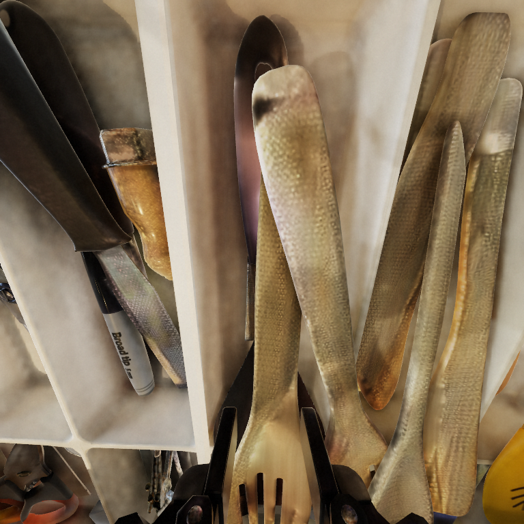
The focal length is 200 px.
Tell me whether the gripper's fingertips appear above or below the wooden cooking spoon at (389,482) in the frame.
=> above
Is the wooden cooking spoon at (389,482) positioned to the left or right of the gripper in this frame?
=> right
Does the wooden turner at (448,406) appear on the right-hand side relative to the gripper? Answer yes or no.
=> yes
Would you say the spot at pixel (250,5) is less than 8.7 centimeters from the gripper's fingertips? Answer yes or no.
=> no
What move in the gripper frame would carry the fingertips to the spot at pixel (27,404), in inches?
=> left: 8.1 inches, down: 1.7 inches and forward: 2.2 inches
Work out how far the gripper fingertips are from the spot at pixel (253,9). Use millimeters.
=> 209 millimeters
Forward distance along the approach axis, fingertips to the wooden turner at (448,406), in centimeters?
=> 1.9 centimeters
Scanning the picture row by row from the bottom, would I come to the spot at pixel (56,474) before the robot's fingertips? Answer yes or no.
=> yes
